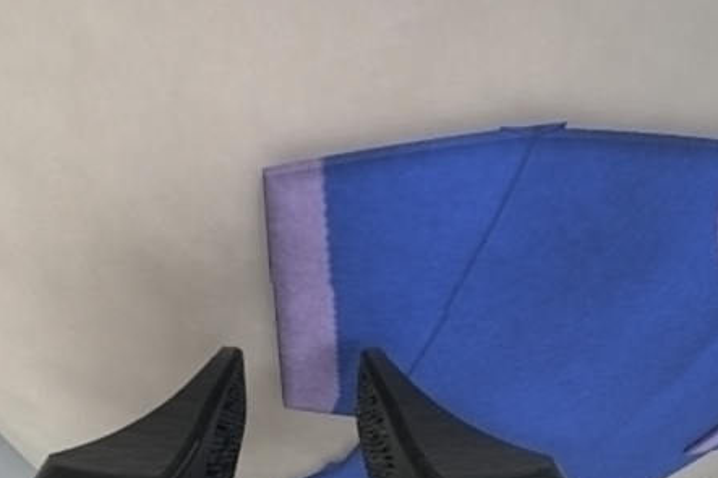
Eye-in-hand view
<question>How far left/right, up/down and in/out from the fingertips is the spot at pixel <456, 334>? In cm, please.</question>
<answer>Right 4.6 centimeters; up 0.8 centimeters; forward 0.7 centimeters</answer>
